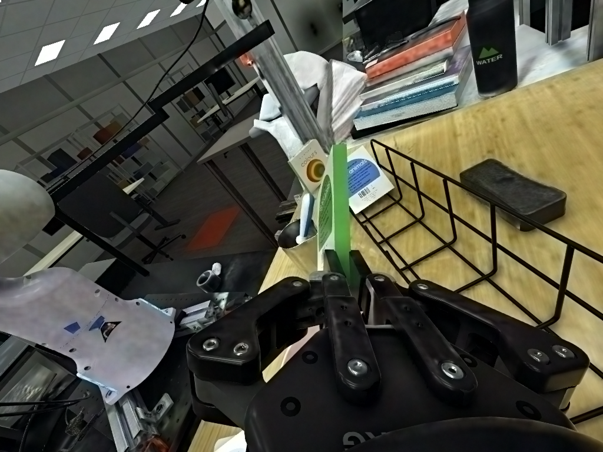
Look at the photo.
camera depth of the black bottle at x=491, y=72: 0.576m
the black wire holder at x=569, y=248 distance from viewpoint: 0.185m
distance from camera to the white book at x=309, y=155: 0.632m
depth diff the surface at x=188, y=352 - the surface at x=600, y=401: -0.120m
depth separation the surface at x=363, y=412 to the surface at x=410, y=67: 0.637m
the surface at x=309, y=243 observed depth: 0.397m
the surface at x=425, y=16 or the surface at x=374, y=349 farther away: The surface at x=425, y=16
